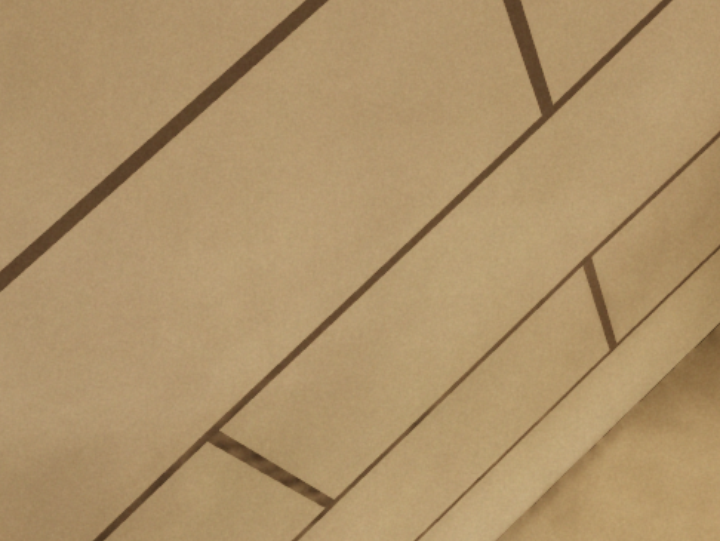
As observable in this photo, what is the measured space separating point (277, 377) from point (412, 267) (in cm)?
1.9

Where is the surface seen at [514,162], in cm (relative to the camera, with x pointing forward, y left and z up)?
(10.8, -1.7, 1.2)

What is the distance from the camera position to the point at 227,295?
0.09 metres

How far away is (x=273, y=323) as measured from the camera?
0.10m

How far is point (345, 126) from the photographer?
8.6 centimetres

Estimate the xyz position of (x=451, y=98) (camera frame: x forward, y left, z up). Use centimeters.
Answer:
(9.4, -0.8, 1.6)

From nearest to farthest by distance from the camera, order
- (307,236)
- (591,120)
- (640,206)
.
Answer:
(307,236)
(591,120)
(640,206)

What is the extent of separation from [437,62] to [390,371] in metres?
0.04

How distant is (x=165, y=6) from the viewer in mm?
66

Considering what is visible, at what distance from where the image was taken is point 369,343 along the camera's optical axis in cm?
11.3

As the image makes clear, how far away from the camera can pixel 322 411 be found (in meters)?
0.12

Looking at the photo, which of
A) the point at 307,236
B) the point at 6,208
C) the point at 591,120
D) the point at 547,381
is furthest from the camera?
the point at 547,381

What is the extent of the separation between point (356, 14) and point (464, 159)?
27mm

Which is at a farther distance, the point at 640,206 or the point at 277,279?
the point at 640,206

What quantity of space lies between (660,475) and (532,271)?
83 millimetres

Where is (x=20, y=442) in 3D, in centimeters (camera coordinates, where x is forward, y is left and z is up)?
(8.4, 2.9, -1.4)

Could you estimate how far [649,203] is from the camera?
139 millimetres

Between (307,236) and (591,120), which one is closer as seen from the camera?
(307,236)

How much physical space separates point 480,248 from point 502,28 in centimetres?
3.1

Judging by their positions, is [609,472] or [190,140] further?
[609,472]

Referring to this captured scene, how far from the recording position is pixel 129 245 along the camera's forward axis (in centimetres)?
7.8

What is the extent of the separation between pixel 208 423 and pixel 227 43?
0.143 feet

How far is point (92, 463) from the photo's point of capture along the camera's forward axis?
0.09 meters
